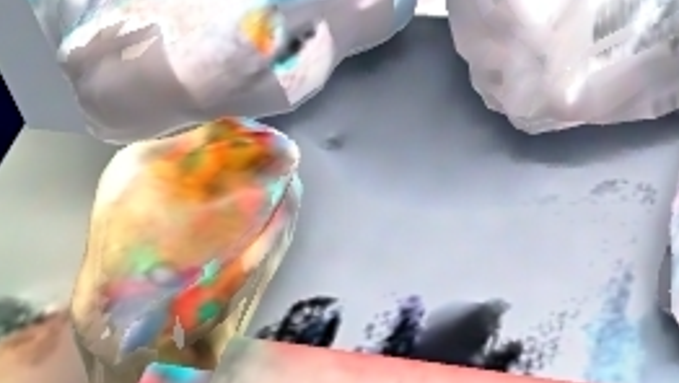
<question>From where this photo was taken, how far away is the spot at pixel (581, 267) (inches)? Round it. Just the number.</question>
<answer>26</answer>
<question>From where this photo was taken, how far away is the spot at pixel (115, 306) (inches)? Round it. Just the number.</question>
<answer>25</answer>
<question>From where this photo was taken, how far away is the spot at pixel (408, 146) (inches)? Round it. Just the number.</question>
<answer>29</answer>
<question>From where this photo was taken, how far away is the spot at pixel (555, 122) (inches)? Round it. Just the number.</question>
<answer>27</answer>
